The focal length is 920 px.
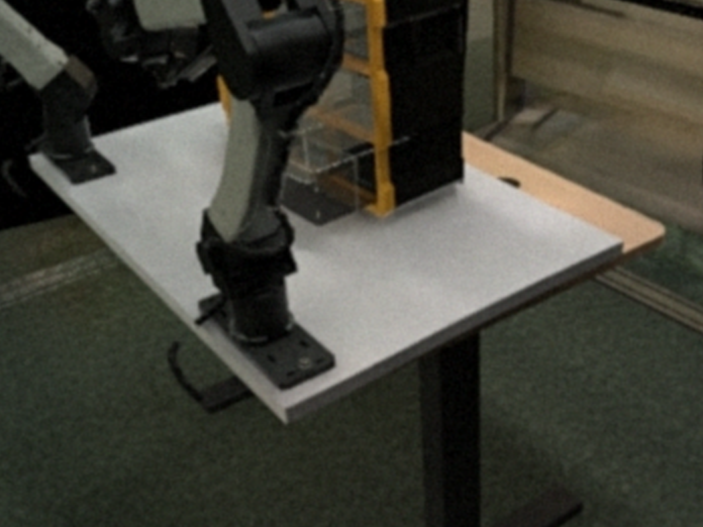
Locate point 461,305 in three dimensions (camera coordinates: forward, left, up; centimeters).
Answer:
(105.6, -12.8, -4.8)

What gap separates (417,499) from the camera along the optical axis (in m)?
1.589

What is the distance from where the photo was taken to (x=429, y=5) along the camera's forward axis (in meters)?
1.128

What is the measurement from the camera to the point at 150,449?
175.7 cm

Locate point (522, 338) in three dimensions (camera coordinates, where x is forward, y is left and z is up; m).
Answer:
(1.954, -0.368, -0.159)

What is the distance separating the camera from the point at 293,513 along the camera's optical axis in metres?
1.588

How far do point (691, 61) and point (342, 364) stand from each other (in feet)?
5.590

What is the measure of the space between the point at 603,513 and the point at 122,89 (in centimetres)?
169.9

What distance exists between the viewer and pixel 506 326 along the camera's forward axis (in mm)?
1996

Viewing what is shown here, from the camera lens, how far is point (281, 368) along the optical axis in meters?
0.966

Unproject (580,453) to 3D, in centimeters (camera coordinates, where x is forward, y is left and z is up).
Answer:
(164.7, -41.5, -34.1)

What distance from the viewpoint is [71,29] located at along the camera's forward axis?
2397mm

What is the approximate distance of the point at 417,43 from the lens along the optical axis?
44.89 inches

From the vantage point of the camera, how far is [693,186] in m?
2.487
